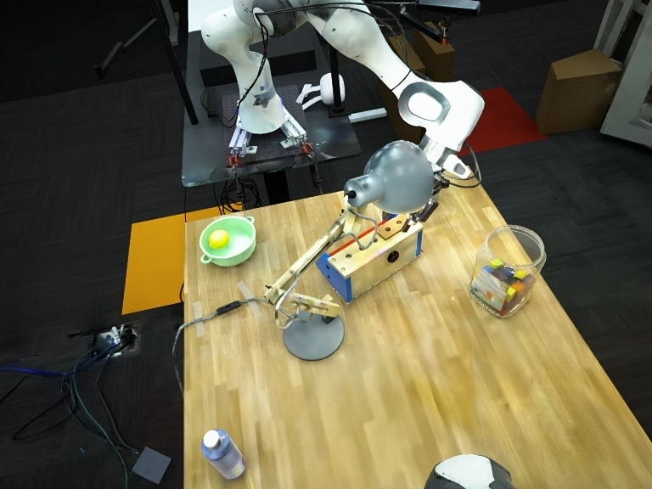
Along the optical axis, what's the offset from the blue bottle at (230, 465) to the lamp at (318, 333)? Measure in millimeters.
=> My estimate is 248 mm.
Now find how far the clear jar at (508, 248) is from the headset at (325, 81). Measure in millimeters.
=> About 998 mm apart.
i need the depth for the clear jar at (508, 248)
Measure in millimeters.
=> 1105 mm.
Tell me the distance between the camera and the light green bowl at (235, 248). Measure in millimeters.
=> Maybe 1307 mm.
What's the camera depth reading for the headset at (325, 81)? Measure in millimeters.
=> It's 1741 mm away.
